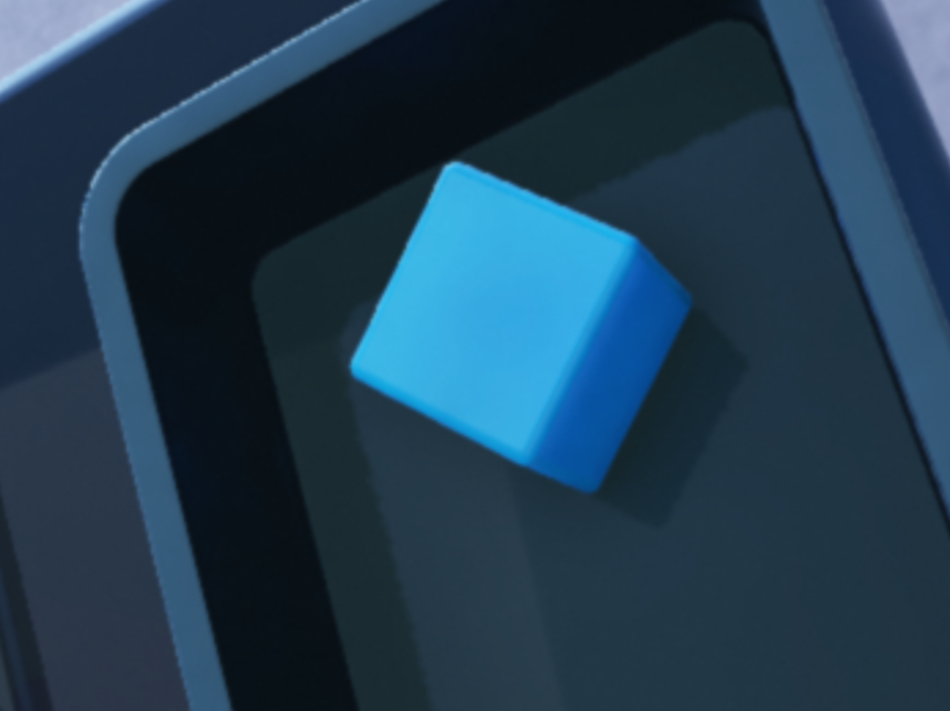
**Give me the range from the camera to the blue cube.
(A) 9.0 centimeters
(B) 18.1 centimeters**
(B)

**Before I do anything, I need to know how wide the blue cube is.
(A) 3.8 centimeters
(B) 0.9 centimeters
(C) 1.8 centimeters**
(A)

